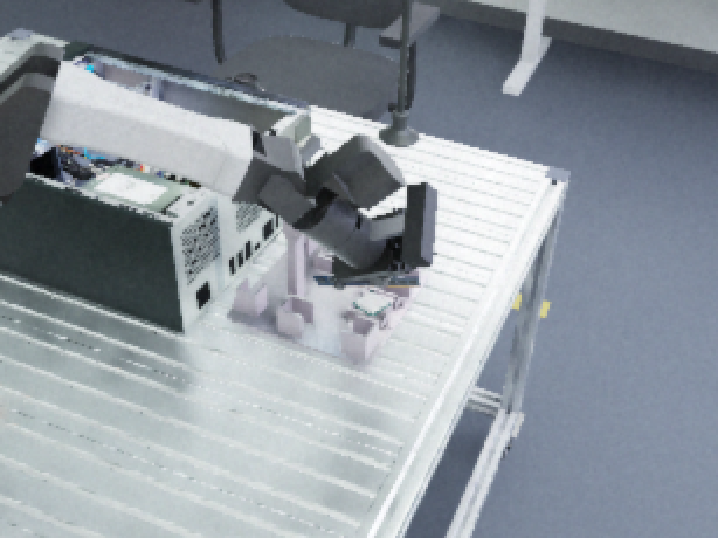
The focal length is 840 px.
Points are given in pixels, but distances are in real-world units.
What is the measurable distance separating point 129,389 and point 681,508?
4.297 feet

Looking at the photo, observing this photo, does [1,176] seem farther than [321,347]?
No

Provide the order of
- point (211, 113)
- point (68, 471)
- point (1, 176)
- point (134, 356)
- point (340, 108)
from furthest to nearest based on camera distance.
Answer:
point (340, 108), point (211, 113), point (134, 356), point (68, 471), point (1, 176)

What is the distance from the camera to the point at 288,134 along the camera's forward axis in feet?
4.059

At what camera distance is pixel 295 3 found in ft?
8.143

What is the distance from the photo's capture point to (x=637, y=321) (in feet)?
7.534

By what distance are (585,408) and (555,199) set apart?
2.682 ft

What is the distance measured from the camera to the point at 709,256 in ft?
8.373

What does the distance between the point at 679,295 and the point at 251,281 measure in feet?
5.301

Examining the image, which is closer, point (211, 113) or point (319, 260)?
point (319, 260)

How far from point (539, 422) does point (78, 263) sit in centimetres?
124.0

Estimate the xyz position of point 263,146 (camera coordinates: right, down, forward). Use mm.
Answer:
(-94, -122, 840)

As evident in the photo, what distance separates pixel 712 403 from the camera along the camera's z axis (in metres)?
2.055

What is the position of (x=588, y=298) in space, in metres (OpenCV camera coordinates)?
(0.665, 0.085, 2.372)

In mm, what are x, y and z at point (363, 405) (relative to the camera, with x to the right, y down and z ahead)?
(7, 167, 1026)

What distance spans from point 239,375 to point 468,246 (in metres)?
0.426

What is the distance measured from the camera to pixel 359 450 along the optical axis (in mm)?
972

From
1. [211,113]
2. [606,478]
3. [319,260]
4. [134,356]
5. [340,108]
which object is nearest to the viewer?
[134,356]

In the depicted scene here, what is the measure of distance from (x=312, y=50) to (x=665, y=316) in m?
1.292

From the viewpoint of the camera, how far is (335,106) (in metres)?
2.216

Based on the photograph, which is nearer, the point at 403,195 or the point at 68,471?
the point at 68,471

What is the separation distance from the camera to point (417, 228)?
881 millimetres

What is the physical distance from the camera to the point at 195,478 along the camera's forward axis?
0.940m
